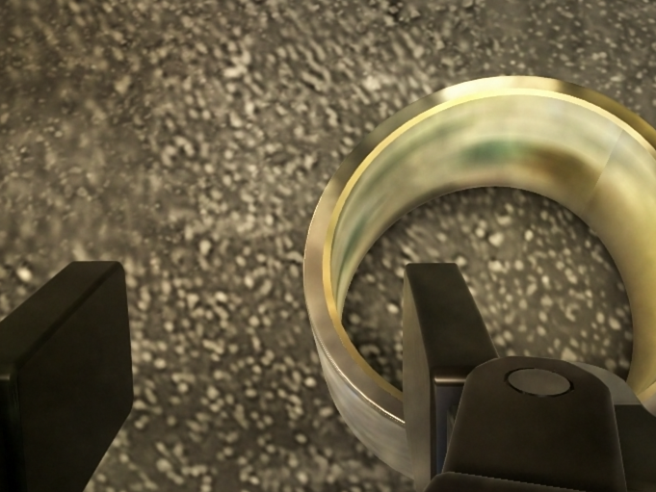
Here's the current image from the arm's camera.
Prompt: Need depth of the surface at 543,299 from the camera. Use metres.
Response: 0.214 metres

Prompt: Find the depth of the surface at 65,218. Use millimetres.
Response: 227 millimetres

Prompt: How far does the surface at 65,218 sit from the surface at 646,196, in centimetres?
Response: 14.8 centimetres

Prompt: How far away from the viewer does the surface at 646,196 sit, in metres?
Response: 0.185 metres

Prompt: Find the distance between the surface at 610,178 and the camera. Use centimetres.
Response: 19.5 centimetres

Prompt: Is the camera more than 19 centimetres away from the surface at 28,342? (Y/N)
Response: N

